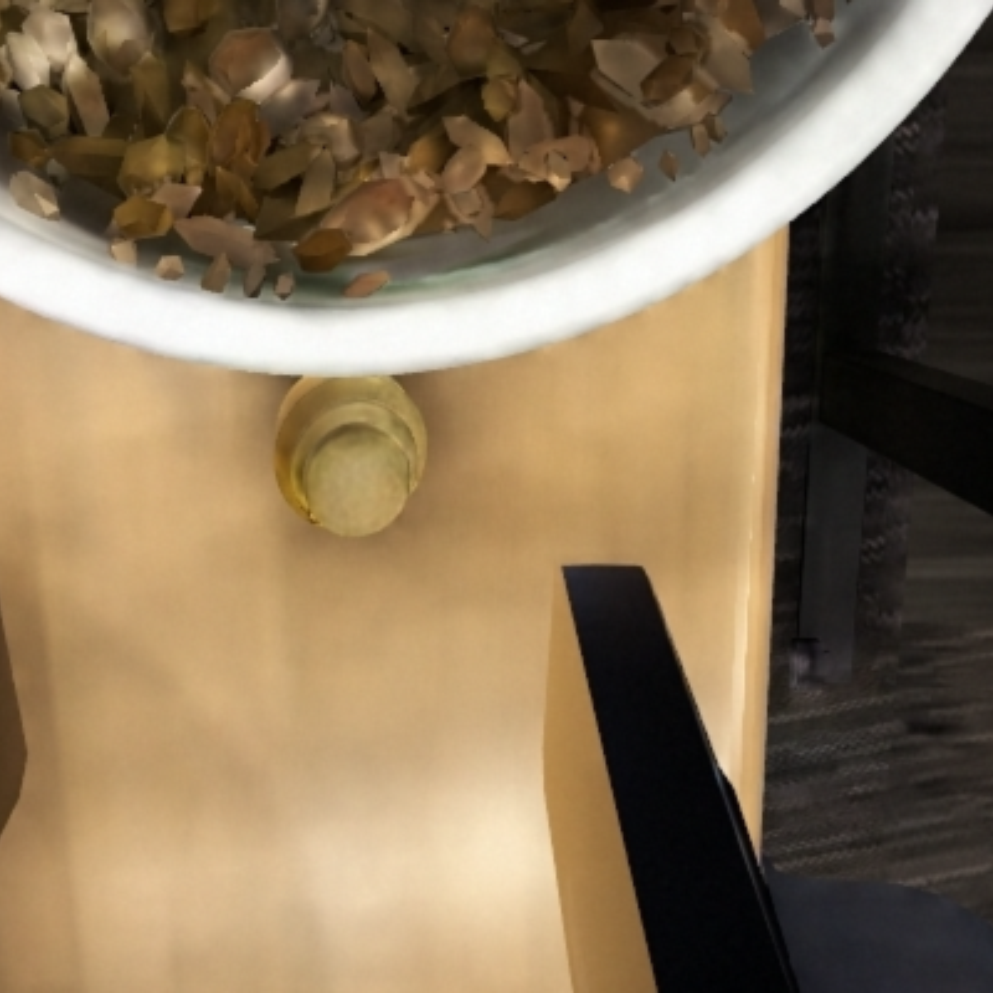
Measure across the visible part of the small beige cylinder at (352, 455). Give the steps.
Real size ~ 1.4 cm
Opposite edges: (273, 455), (426, 455)
Apparent size = 426 - 273 = 153 px
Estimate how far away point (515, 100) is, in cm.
6.7
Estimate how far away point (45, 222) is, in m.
0.066
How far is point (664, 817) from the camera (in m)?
0.057
